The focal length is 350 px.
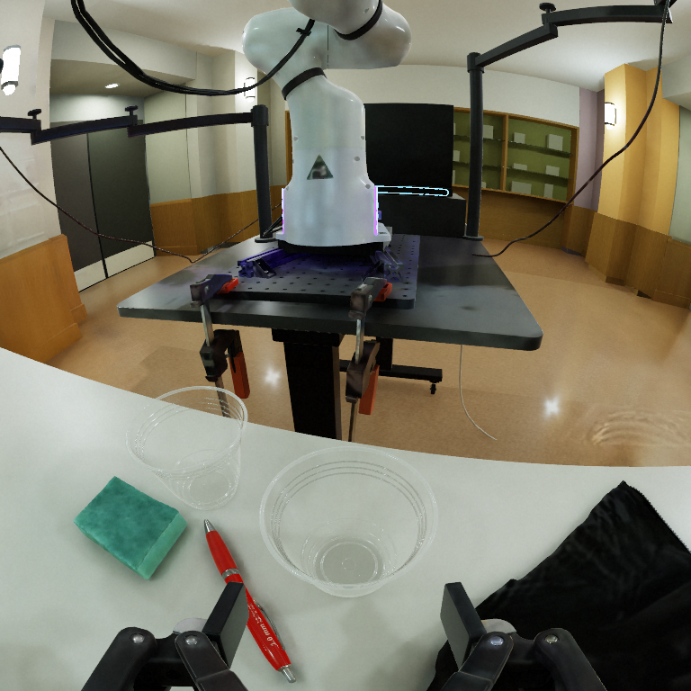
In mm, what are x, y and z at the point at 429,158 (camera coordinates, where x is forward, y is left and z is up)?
(782, -215, 478)

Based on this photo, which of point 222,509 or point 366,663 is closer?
point 366,663

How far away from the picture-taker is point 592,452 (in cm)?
122.6

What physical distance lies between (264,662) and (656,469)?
15.29 inches

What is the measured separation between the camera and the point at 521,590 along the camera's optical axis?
161 mm

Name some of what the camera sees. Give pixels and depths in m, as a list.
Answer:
- clear cup [203, 458]: 0.282 m
- red pen [280, 659]: 0.135 m
- green sponge [122, 516]: 0.205 m

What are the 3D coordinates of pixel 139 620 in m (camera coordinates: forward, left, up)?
(0.150, 0.137, -0.183)

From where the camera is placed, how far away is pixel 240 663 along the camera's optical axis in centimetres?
13.7

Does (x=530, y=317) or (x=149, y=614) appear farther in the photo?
(x=530, y=317)

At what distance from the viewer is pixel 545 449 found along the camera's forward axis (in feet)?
4.200

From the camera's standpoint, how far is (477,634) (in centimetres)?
8.4

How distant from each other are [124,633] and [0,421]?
1.530 feet

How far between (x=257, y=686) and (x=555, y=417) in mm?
1722

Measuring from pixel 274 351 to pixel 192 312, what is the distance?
165.3cm

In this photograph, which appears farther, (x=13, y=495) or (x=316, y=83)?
(x=316, y=83)

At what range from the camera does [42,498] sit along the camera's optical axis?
8.66 inches

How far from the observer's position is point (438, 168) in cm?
79.1

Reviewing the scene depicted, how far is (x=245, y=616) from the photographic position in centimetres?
11.3
